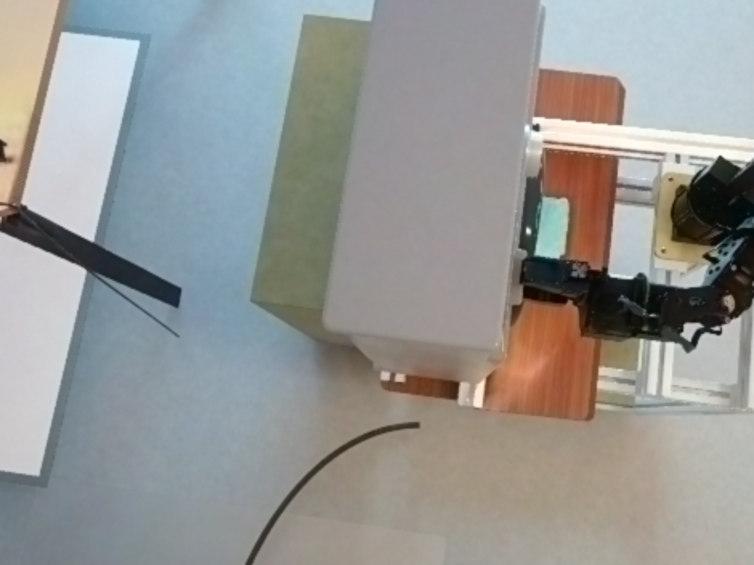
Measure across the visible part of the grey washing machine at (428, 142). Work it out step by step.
Physical span ≈ 14.1 cm
Opposite edges: (352, 134), (522, 153)
Apparent span = √((522 - 352)² + (153 - 134)²) = 171 px
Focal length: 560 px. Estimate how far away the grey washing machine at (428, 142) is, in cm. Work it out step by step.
Distance = focal length × physical span / apparent span = 560 × 14.1 / 171 = 46.2 cm
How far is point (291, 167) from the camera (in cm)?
113.7
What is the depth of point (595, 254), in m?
0.943
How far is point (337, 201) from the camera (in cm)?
112.4
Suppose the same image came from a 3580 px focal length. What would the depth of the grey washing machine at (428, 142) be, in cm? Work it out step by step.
Distance = focal length × physical span / apparent span = 3580 × 14.1 / 171 = 295.2 cm
